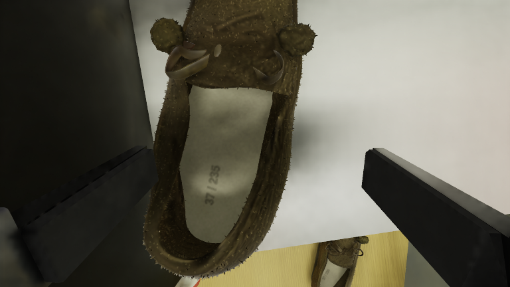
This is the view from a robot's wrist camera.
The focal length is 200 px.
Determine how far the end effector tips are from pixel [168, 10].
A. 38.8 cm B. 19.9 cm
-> B.
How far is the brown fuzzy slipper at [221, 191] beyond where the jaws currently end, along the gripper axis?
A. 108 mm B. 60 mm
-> B.
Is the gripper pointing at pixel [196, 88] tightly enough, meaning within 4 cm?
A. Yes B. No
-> B.
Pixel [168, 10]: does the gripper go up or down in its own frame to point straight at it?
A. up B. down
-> A.
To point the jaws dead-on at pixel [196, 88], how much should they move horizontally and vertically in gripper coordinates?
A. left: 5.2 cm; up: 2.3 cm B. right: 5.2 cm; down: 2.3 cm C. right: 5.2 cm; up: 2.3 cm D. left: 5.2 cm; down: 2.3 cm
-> A.
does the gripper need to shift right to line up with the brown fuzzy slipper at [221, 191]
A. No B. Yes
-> A.
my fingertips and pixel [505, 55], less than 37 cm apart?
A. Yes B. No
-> A.
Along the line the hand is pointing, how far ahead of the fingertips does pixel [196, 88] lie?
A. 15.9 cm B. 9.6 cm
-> B.
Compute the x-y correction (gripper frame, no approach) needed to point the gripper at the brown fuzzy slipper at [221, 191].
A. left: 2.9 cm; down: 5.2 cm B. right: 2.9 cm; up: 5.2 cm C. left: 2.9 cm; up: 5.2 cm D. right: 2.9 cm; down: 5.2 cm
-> A.
